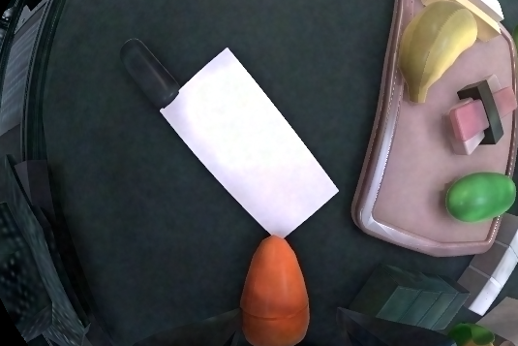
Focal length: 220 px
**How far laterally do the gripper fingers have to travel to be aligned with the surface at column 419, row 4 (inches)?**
3.9 inches to the right

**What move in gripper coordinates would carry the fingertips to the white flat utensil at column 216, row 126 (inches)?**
1.6 inches to the left; 4.0 inches up; 0.6 inches forward

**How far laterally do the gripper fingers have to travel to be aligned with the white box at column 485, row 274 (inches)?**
6.5 inches to the right

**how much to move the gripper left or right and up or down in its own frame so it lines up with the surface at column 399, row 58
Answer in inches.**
2.4 inches to the right; 5.6 inches up

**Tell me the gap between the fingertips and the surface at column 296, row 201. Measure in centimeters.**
6.5 centimeters

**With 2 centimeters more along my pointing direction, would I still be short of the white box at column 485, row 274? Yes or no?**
No

